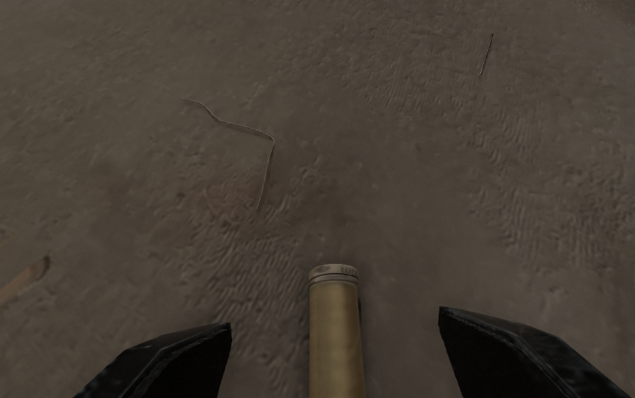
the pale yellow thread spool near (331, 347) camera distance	3.3 inches.
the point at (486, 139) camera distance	5.3 inches.
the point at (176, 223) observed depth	5.1 inches.
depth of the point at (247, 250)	4.7 inches.
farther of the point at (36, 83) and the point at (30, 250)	The point at (36, 83).
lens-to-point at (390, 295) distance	4.3 inches.
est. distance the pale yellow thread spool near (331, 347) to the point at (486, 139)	4.6 inches.
